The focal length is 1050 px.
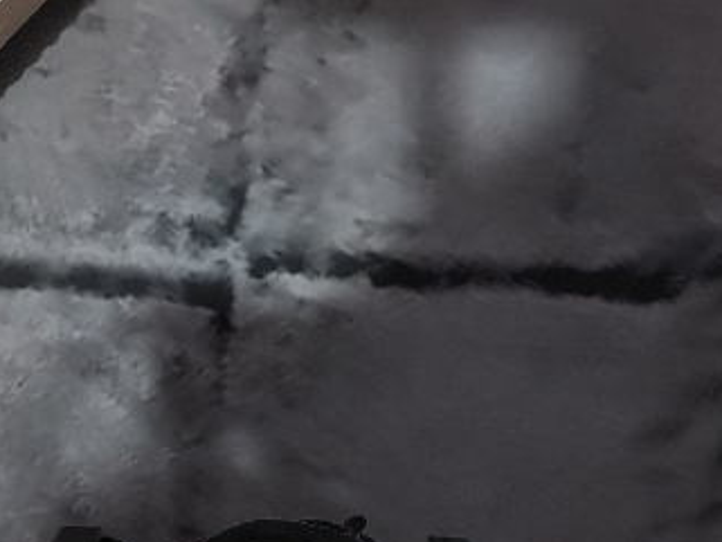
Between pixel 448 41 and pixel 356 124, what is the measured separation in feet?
0.09

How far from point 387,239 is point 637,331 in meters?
0.06

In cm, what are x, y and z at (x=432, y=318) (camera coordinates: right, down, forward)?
(1.6, 1.1, 24.4)

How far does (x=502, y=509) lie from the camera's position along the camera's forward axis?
9.78 inches

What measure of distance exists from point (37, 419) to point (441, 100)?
0.392ft

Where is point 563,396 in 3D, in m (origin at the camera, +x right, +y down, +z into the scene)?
(0.046, 0.029, 0.245)

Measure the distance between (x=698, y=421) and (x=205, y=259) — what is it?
118 millimetres

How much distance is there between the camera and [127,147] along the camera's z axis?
0.770ft

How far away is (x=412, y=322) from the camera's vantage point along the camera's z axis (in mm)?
244

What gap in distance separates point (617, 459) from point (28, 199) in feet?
0.48

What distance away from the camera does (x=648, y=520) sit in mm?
249

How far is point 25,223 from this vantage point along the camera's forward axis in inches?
9.30

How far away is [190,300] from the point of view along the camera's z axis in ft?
0.79

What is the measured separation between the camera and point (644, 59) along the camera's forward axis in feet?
0.77

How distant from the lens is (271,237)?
0.786 ft

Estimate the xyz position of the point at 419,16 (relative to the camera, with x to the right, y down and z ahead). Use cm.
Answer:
(1.3, -5.6, 23.3)

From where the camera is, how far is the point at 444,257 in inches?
9.53

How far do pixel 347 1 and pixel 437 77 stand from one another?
0.03 metres
